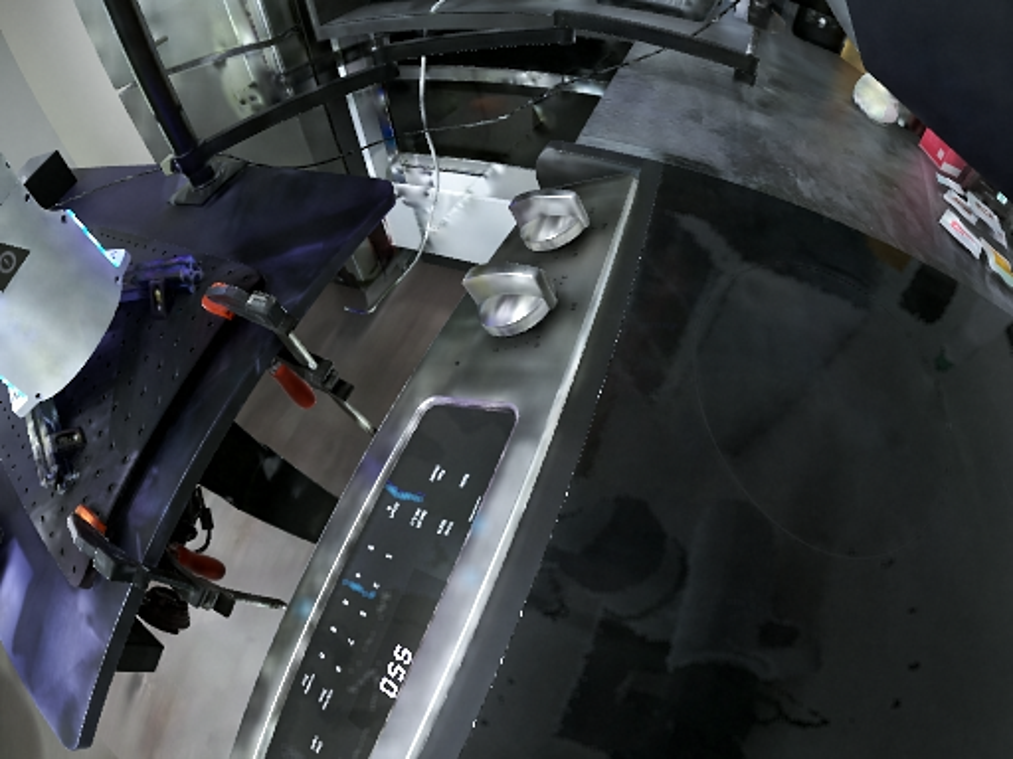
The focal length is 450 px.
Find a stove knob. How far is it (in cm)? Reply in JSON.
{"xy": [523, 303], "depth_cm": 25.4}
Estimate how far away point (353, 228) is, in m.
0.362
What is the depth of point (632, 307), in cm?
25.3
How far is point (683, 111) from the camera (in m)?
0.396
